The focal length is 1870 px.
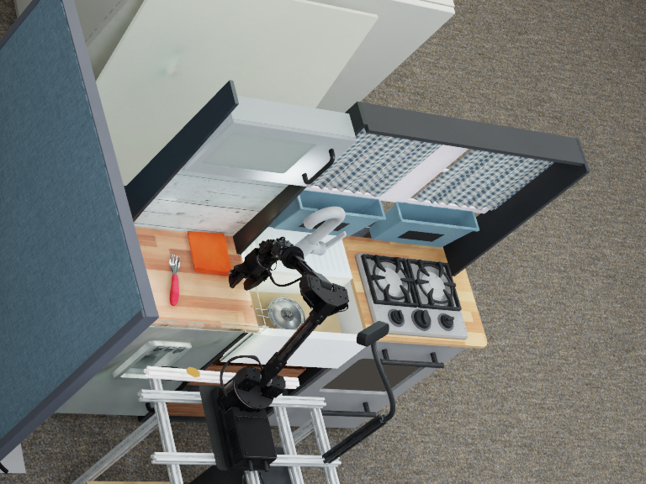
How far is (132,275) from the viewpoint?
12.351 feet

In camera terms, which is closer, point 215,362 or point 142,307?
point 142,307

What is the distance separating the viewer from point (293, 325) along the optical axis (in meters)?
4.392

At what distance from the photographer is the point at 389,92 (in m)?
5.775

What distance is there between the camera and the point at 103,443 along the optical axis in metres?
4.485

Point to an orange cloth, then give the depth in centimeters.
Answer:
[216,253], 425.8 centimeters

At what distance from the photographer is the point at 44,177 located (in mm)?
4055

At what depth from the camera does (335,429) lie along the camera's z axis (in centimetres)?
494.1

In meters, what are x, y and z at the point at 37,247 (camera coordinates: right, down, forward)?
(-0.621, 0.012, 4.065)

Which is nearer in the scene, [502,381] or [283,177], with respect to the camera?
[283,177]

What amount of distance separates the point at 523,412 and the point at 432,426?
36.7 centimetres

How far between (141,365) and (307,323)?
0.612m

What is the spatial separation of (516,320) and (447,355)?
979mm

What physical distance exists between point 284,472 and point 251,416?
245mm

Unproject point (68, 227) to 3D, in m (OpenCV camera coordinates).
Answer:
(-0.540, -0.031, 3.967)

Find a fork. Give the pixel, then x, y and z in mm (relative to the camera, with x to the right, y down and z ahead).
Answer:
(174, 280), at (-328, 85, 4133)

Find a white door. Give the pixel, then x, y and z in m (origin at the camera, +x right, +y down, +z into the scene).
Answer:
[245, 138], at (-0.161, -0.215, 3.863)

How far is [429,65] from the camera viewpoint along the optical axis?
595.8 cm

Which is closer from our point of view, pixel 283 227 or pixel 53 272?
pixel 53 272

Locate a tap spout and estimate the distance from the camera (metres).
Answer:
[339,214], 4.243 metres

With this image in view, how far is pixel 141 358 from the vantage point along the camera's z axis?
4217mm
